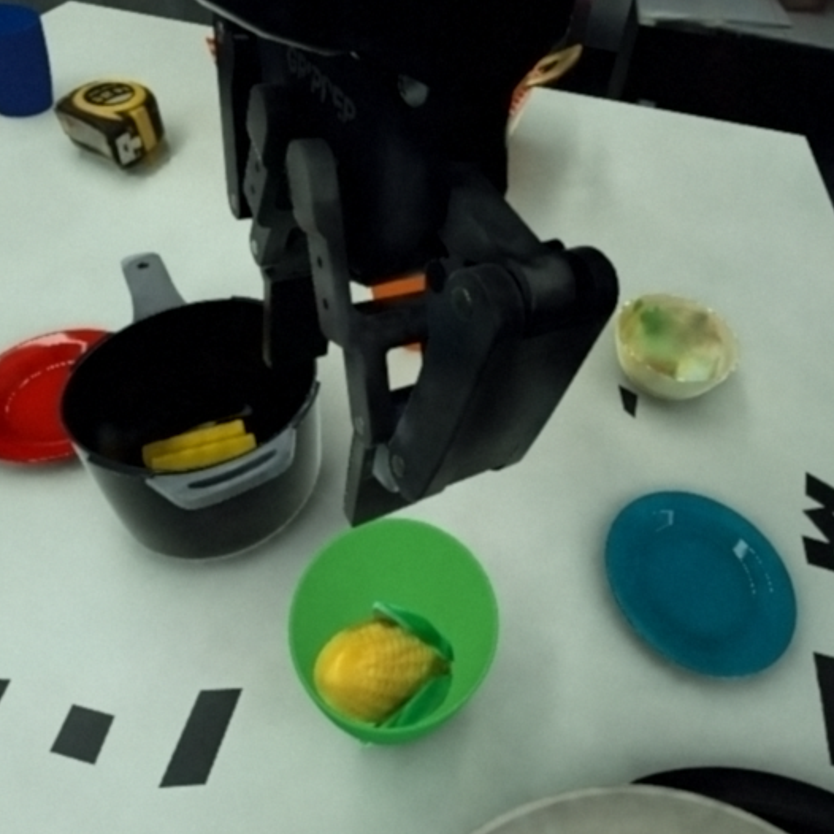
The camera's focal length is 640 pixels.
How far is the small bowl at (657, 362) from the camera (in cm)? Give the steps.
Real size ≈ 8.3 cm
Edge pixels: (616, 346), (740, 346)
Apparent size = 740 − 616 = 124 px
Depth = focal length × real size / apparent size = 640 × 8.3 / 124 = 42.8 cm
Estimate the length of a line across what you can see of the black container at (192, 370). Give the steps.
Real size ≈ 13.1 cm
Edge pixels: (136, 540), (253, 298)
Apparent size = √((253 − 136)² + (540 − 298)²) = 269 px
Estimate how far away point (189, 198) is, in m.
0.534
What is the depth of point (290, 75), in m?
0.139
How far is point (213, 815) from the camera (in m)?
0.252
